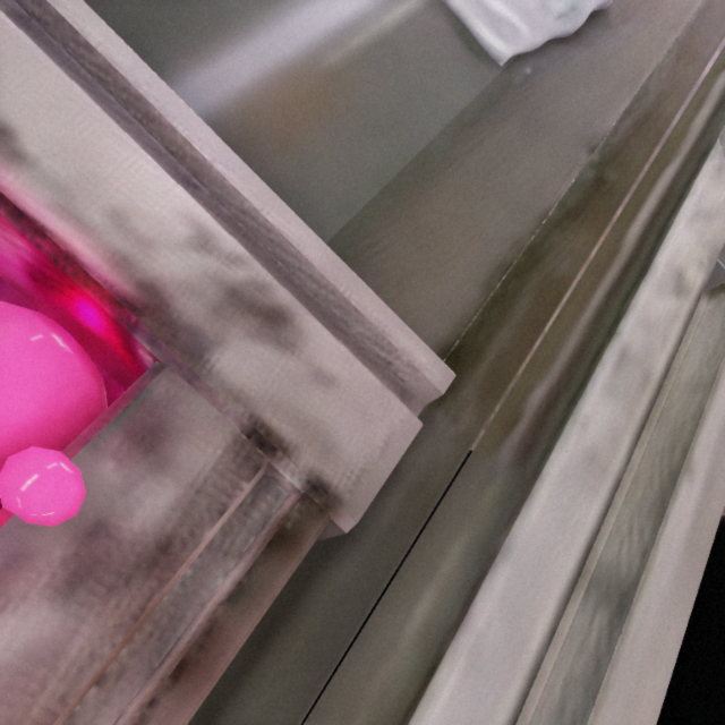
Prompt: depth from camera for the surface at column 95, row 181
Measure in mm.
Response: roughly 124 mm

Prompt: How far is the surface at column 261, row 201 from where the picture was taken? Measure in mm.
Response: roughly 141 mm

Prompt: Does the surface at column 423, row 469 lie farther from the camera than the surface at column 162, row 299? (yes/no)
Response: yes

Prompt: Quick one: depth of the surface at column 566, row 557? Measure in mm.
Response: roughly 150 mm

Prompt: Which sits further from the lens, the surface at column 410, row 214 or the surface at column 664, row 113?
Response: the surface at column 664, row 113

